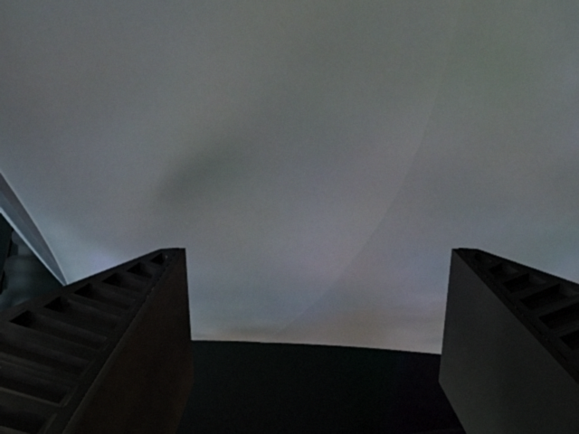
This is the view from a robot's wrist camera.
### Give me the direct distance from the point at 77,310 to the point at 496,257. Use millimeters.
I get 65 millimeters.

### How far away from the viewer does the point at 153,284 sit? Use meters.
0.070 meters.

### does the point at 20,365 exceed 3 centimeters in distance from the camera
Yes.

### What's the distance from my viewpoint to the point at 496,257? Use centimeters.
Approximately 8.0 centimeters.

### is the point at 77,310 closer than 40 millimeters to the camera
No.

